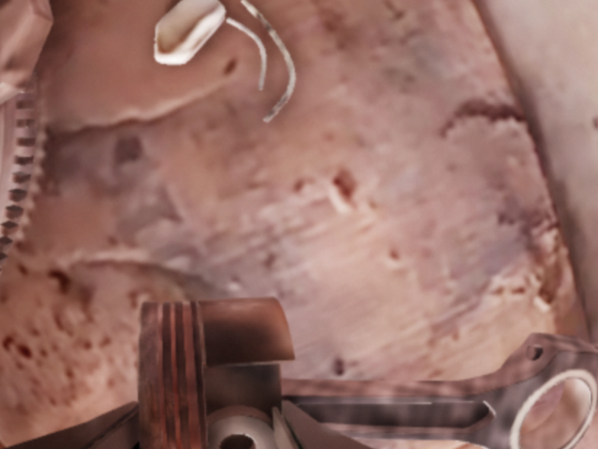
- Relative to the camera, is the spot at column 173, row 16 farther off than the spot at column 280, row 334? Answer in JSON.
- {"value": true}
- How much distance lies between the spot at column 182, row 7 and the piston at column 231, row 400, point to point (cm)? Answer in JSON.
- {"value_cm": 16.2}
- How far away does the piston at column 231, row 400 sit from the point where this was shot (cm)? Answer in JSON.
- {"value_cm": 13.8}
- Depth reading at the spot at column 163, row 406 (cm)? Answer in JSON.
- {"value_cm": 12.6}
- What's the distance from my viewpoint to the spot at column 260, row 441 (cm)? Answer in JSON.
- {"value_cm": 13.8}
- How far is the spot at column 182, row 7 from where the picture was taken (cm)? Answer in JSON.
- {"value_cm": 20.5}
